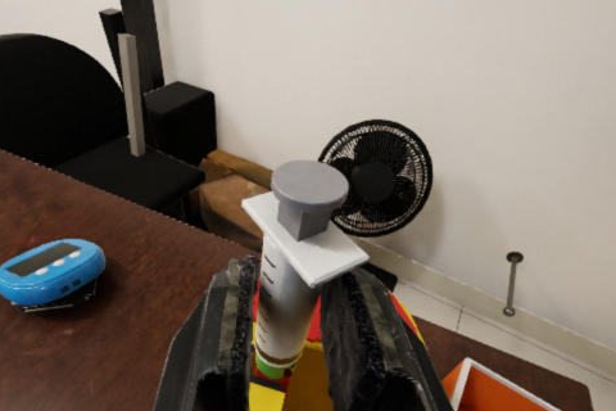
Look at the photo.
the blue rounded block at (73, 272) left/right of gripper: left
